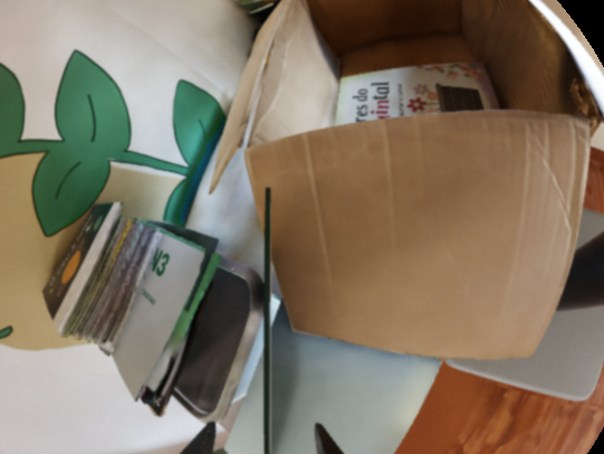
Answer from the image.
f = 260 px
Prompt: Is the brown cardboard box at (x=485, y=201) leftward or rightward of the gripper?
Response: right

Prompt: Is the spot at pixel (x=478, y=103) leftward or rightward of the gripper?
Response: right

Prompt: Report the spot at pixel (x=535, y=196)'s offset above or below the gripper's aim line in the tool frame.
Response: up: 0.103 meters

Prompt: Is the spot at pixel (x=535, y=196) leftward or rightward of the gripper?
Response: right

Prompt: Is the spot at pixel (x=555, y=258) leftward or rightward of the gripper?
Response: right

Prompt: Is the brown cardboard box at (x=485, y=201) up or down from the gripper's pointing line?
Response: up

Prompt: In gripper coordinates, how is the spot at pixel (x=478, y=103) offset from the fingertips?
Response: right: 0.292 meters, up: 0.258 meters, forward: 0.187 meters

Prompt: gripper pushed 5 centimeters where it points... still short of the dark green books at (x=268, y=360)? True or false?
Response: false

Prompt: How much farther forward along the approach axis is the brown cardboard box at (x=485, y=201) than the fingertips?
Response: 0.050 meters

